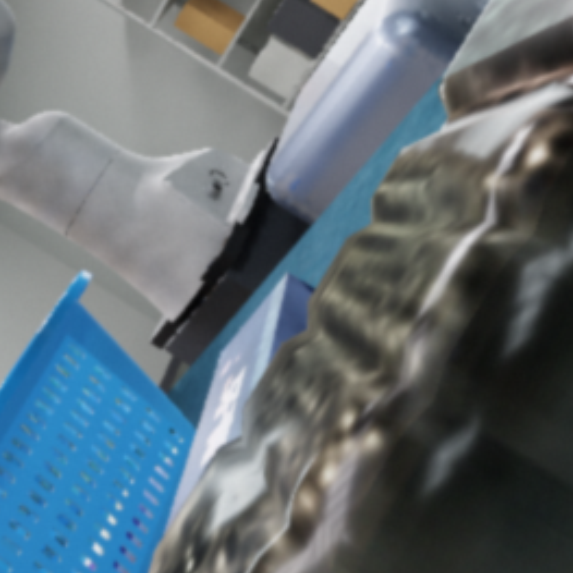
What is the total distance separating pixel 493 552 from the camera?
0.258 ft

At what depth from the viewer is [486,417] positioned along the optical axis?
81mm

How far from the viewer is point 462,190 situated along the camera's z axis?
9.5 cm

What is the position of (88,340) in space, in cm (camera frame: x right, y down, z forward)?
(-10.0, 2.7, 37.8)

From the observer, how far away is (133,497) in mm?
357

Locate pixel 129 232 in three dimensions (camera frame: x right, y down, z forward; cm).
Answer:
(-15.4, -5.4, 72.9)

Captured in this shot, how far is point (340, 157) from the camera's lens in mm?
636

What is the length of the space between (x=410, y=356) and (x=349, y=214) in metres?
0.340

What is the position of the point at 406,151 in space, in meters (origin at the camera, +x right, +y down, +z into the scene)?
(0.018, -0.022, 0.124)

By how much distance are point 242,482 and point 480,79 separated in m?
0.067

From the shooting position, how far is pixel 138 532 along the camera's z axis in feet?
1.152

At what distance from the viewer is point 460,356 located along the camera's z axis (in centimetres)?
8.2

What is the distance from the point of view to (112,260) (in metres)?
0.752

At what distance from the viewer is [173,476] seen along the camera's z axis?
1.247 feet
